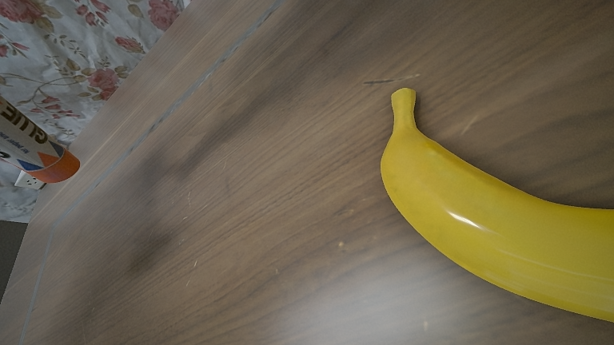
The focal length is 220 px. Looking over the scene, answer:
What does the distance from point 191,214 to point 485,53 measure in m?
0.27

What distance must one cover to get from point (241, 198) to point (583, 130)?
0.21 m

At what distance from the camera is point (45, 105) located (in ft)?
1.62

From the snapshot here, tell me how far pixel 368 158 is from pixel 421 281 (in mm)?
76

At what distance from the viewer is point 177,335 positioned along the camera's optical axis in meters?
0.18

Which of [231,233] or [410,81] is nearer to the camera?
[410,81]

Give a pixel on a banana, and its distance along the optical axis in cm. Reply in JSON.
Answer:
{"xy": [513, 256], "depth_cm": 7.3}

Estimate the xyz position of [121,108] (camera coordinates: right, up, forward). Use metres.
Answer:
(-0.395, 0.137, 0.461)

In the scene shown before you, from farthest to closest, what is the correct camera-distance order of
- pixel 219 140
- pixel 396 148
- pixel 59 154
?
pixel 219 140 → pixel 59 154 → pixel 396 148

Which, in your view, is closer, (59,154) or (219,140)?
(59,154)

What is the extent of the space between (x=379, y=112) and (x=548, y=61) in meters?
0.09

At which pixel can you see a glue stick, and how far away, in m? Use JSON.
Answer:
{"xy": [33, 144], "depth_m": 0.144}

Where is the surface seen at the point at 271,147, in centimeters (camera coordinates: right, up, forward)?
(-3.2, 2.3, 19.5)

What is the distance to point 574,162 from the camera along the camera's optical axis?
0.10 metres

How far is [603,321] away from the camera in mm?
79

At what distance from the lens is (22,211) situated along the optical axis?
647 millimetres

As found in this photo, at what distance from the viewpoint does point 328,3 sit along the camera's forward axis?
0.705 feet

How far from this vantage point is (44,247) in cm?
44.3

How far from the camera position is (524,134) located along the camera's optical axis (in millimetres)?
107
